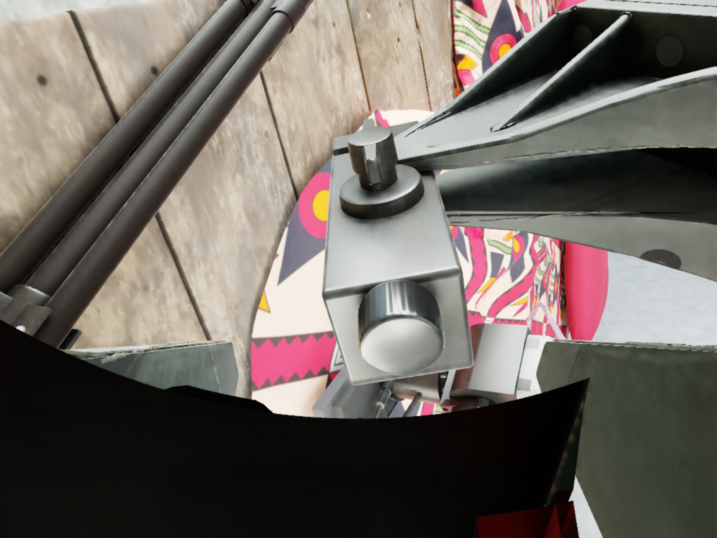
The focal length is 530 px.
> I need to know which of the black phone clamp at (374, 254) and pixel (474, 225) is farther from the camera. Answer in JSON.
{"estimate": "pixel (474, 225)"}
> Find the real distance, not the image one, between pixel (10, 288) and the black tripod at (232, 66). I need it in cm. No need to be exact. Answer in JSON.
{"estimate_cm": 19}
> How far does the small black wing screw at (376, 174) sit from pixel (400, 525)? I need it in cm. No need to be exact. Answer in JSON.
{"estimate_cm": 11}
> Guess how far the small black wing screw at (376, 174) is from the lens. I need it in cm. No need to be exact. Answer in JSON.
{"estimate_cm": 12}
> between the black tripod at (232, 66) and pixel (400, 525) which is further from camera
Answer in JSON.
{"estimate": "black tripod at (232, 66)"}
